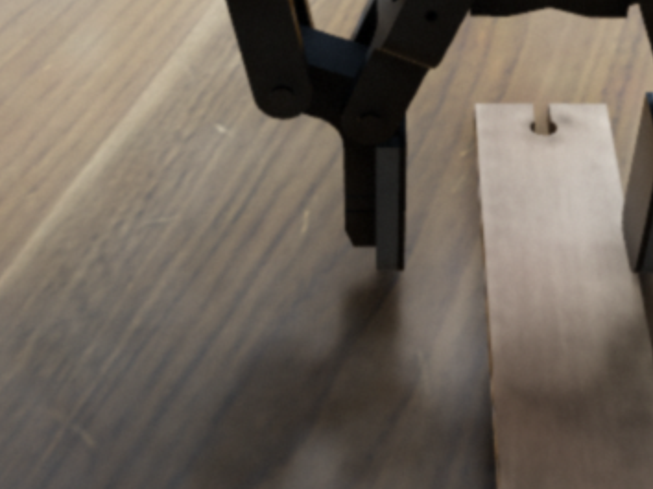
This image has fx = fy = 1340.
Q1. Along the viewing direction, how far away is the surface at (x=465, y=91) (inches)? No need to be exact.
A1. approx. 15 inches

Q2. Along the viewing direction, how far away is the surface at (x=438, y=174) (inches)? No need to be exact.
A2. approx. 14 inches

Q3. Along the viewing direction, how far away is the surface at (x=124, y=462) (inches)? No need to be exact.
A3. approx. 11 inches

Q4. Along the viewing direction, how far away is the surface at (x=617, y=240) (inches)? No need to be exact.
A4. approx. 13 inches

Q5. Along the viewing direction, how far away is the surface at (x=130, y=244) (inches)? No need to be exact.
A5. approx. 13 inches

Q6. Along the viewing direction, how far away is the surface at (x=312, y=478) (inches)? No need to be exact.
A6. approx. 11 inches

